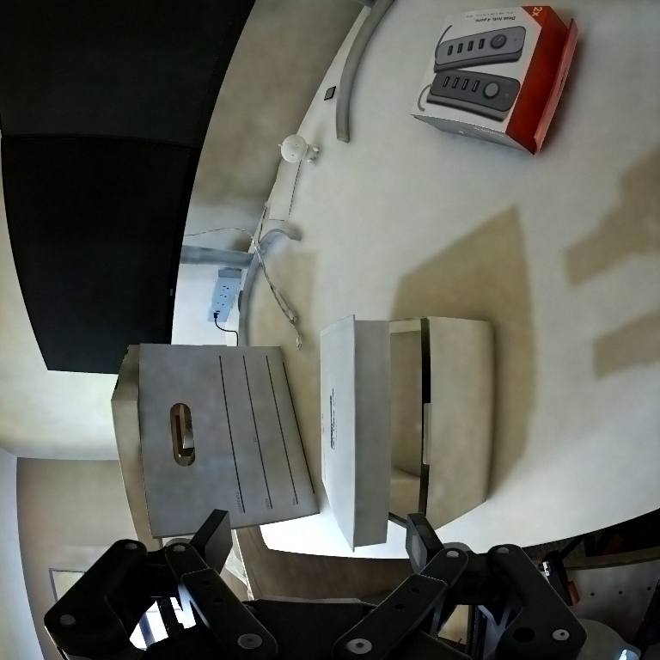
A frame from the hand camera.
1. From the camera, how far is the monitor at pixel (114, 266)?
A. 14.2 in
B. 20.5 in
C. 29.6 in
B. 20.5 in
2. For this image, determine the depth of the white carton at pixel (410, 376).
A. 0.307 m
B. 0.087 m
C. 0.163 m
A. 0.307 m
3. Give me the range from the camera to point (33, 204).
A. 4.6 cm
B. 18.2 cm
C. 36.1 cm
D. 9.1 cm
C. 36.1 cm
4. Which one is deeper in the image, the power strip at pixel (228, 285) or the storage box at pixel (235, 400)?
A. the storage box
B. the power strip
B. the power strip
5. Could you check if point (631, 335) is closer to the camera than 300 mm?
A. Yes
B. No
A. Yes
